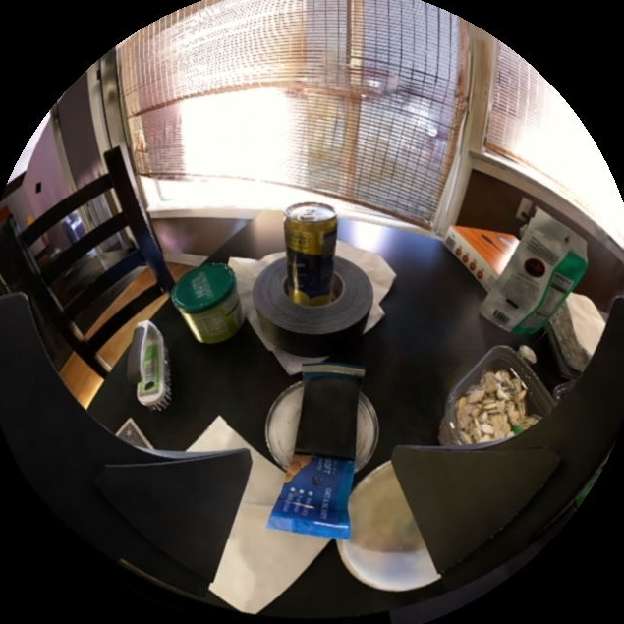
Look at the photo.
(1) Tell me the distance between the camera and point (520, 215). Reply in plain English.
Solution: The distance from the camera to point (520, 215) is 70.1 centimetres.
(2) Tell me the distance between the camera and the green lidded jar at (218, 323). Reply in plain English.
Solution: The distance from the camera to the green lidded jar at (218, 323) is 26.0 centimetres.
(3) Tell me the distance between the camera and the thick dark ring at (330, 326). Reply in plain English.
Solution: The distance from the camera to the thick dark ring at (330, 326) is 24.1 centimetres.
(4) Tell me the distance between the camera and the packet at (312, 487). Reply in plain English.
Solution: The distance from the camera to the packet at (312, 487) is 11.5 centimetres.
